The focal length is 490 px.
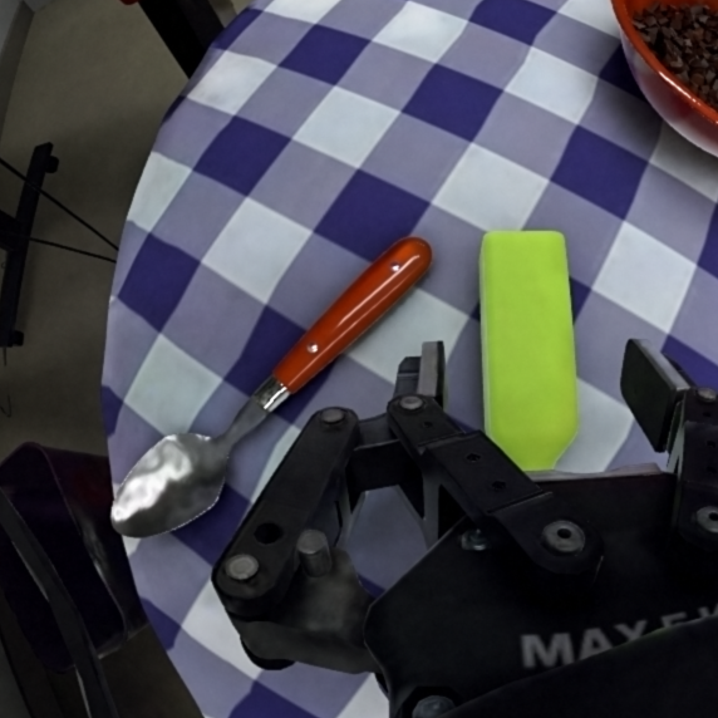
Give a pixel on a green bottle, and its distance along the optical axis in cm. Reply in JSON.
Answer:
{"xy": [536, 382], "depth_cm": 17.2}

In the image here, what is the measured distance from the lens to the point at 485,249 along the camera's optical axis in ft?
0.606

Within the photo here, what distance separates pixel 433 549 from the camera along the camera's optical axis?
7.9 centimetres

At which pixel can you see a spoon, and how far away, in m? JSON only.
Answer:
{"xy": [139, 512], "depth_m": 0.208}

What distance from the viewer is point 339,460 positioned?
0.333 feet

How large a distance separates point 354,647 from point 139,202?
10.30 inches

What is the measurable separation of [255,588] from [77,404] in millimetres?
1224

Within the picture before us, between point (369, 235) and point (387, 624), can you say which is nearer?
point (387, 624)

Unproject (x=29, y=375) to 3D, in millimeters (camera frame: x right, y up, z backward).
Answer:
(-887, -64, -1131)

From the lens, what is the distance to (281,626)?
2.84 inches

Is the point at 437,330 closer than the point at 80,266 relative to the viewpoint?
Yes

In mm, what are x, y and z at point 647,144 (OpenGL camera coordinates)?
(150, 111, -210)

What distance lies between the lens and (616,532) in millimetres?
75

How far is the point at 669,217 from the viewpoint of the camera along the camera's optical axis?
203mm

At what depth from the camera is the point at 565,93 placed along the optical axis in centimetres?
22.3

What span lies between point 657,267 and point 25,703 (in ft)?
5.158

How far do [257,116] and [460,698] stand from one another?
0.907ft

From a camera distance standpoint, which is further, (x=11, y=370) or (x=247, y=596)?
(x=11, y=370)

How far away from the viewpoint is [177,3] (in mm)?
421
